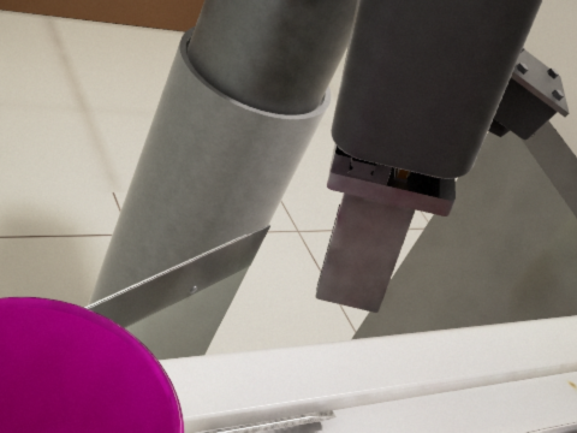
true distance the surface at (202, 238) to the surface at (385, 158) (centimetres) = 75.2
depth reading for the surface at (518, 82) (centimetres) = 28.3
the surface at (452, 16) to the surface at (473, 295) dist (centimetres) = 90.2
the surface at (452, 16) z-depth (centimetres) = 21.0
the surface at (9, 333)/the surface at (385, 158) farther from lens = surface at (9, 333)
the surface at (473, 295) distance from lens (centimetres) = 107.8
